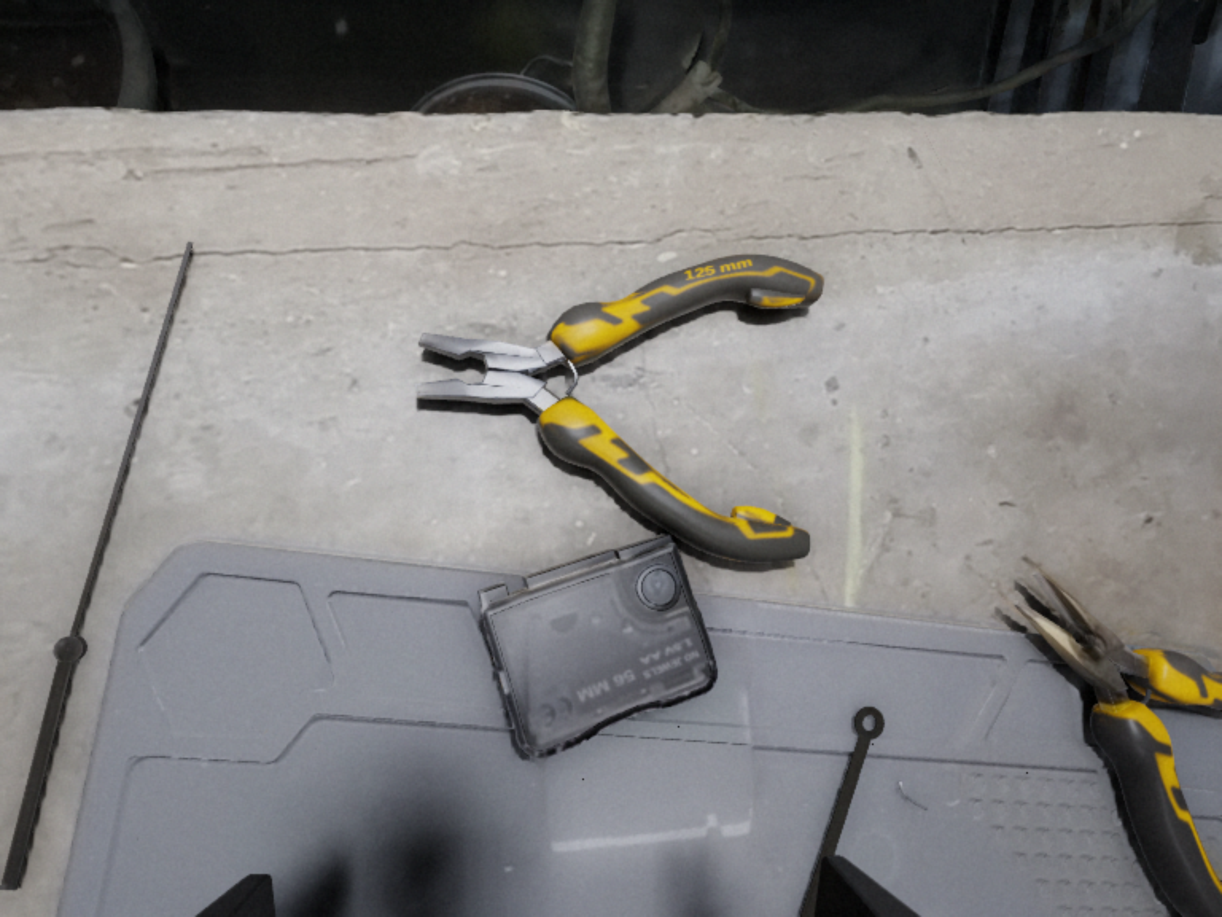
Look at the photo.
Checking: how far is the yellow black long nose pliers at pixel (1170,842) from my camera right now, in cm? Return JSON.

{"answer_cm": 20.8}

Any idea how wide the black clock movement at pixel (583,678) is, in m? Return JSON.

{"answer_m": 0.058}

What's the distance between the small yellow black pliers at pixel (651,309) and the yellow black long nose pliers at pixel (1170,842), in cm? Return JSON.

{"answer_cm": 22.8}

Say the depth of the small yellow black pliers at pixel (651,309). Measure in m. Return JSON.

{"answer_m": 0.200}

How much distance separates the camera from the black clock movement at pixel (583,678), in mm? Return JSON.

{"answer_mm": 183}

